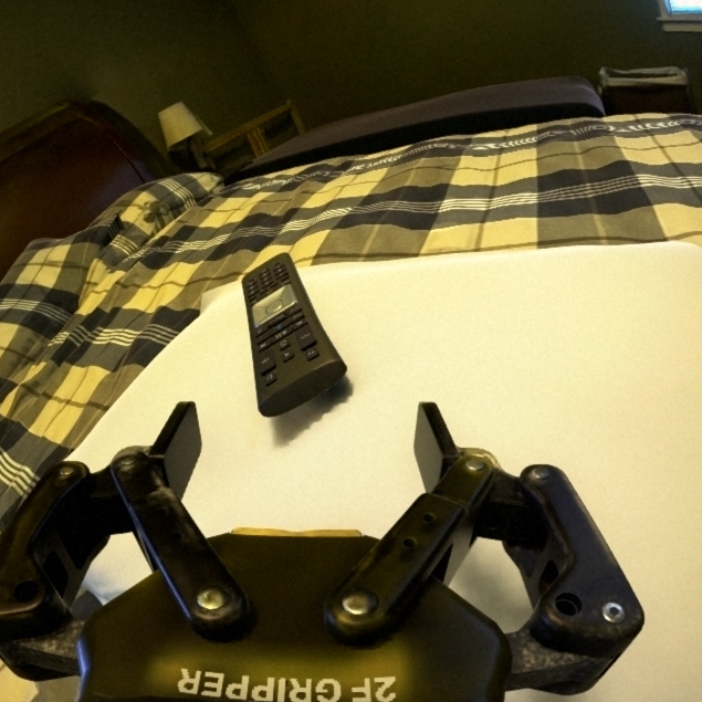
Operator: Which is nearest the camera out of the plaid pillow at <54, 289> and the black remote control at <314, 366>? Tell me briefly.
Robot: The black remote control is closest.
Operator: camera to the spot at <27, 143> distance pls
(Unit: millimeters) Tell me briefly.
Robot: Close to 1240 mm.
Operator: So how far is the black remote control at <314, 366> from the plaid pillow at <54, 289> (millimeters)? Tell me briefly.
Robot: ~1069 mm
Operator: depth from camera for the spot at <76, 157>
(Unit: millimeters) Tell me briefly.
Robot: I'd estimate 1355 mm.
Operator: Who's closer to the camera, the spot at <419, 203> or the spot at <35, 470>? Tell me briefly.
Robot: The spot at <35, 470>, by the look of it.
